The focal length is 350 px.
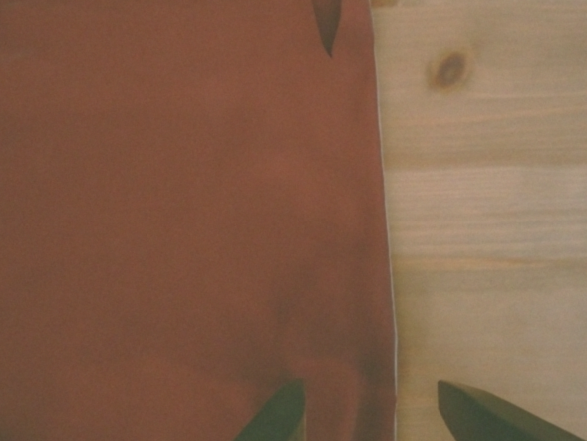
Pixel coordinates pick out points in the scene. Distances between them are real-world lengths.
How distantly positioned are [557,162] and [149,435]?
0.749 ft

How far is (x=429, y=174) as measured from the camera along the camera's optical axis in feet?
0.547

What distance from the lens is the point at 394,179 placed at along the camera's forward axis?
0.167 m

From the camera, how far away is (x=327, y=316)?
154 mm

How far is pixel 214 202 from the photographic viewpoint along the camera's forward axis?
0.164 m

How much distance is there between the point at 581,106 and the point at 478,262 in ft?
0.292

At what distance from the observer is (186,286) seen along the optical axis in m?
0.163

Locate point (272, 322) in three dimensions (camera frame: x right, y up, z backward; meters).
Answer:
(-0.010, -0.047, -0.160)

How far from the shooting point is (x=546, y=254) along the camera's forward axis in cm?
16.4

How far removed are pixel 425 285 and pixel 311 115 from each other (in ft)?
0.316

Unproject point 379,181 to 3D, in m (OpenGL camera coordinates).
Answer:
(0.040, 0.018, -0.163)

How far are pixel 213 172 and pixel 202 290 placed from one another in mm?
56

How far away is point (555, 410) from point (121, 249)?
8.47 inches

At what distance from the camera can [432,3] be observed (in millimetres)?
171

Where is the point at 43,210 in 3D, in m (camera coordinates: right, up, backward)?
(-0.120, 0.005, -0.165)

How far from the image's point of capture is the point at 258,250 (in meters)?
0.163

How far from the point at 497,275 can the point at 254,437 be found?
132mm

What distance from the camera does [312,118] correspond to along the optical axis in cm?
16.4
